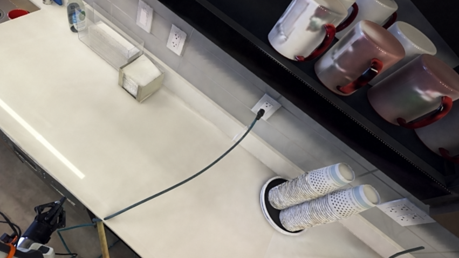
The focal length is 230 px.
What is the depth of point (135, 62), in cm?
101.8
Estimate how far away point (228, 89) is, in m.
0.942
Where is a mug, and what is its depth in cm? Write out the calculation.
Pixel: (419, 88)
Edges: (400, 68), (436, 121)
Apparent span = sqrt((436 - 400)^2 + (121 - 68)^2) = 64 px
Physical span ≈ 9.5 cm
Distance from the camera = focal length * physical span / apparent span = 230 * 9.5 / 64 = 34.1 cm
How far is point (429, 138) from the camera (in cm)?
39.4
